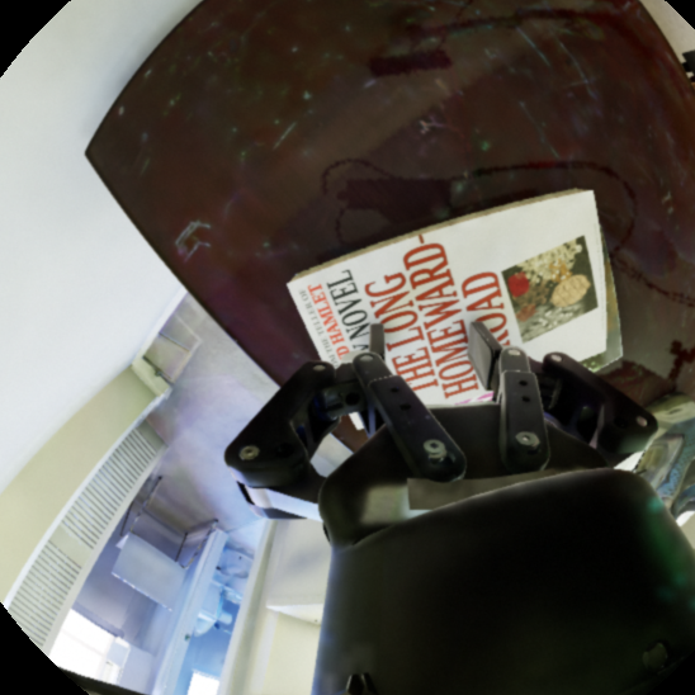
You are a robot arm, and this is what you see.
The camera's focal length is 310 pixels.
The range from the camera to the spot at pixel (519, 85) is thirteen centimetres.
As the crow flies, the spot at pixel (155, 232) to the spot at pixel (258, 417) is twenty centimetres.
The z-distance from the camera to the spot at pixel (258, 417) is nine centimetres.
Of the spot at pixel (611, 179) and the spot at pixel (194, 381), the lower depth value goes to the spot at pixel (611, 179).
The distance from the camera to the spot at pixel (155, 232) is twenty centimetres.
